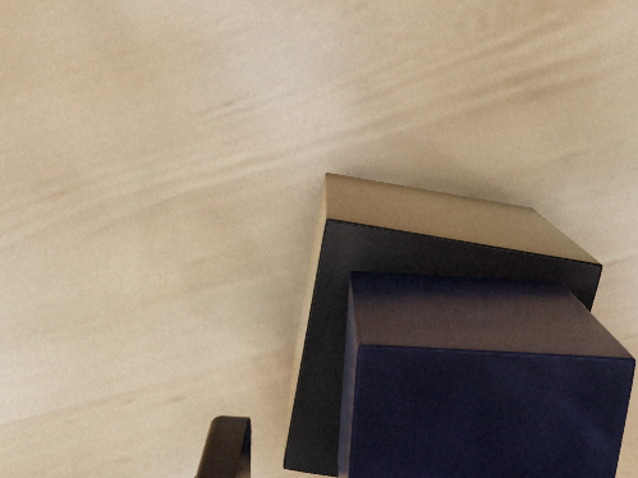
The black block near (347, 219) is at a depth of 0.192 meters.
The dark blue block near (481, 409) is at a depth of 0.145 meters.
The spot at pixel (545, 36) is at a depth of 0.246 meters.
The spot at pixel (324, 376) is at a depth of 0.198 meters.
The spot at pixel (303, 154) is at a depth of 0.254 meters.
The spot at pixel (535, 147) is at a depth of 0.253 meters.
